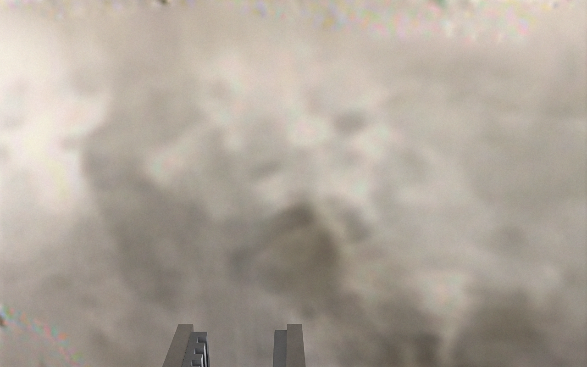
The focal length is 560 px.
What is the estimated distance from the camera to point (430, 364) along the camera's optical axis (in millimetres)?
238

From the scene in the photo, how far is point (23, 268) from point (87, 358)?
1.93 inches

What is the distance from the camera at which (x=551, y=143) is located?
0.214 metres

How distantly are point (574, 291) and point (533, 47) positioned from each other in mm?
99

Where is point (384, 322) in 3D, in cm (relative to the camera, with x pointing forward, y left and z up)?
(23.5, -3.9, -5.9)

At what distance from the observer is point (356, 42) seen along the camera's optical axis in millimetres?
211

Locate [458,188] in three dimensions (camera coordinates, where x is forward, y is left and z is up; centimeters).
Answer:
(22.0, -6.5, -0.2)

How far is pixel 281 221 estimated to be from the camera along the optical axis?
22.9 cm

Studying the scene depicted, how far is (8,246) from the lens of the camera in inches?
9.49

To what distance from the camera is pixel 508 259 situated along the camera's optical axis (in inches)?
8.86

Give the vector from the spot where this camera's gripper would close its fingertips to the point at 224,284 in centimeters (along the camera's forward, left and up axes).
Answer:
(10.1, 1.6, -0.3)

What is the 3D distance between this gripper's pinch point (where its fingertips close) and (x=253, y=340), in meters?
0.109

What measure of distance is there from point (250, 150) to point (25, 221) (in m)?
0.102

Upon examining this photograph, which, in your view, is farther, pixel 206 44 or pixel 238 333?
pixel 238 333

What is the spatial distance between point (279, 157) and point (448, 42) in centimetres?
7.8

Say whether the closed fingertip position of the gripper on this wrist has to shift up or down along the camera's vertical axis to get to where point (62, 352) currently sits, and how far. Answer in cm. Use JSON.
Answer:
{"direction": "down", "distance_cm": 3.6}

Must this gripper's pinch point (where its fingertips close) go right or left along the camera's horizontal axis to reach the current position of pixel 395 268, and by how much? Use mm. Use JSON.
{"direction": "right", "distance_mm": 55}

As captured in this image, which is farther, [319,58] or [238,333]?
[238,333]

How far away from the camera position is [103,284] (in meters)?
0.241

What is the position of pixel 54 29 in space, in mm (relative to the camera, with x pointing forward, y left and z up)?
(219, 94, 60)

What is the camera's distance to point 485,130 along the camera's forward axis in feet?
0.703

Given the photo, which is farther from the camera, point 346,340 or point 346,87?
point 346,340

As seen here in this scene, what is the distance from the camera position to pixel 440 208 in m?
0.222

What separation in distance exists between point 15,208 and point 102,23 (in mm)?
87

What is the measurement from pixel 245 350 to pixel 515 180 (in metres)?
0.133
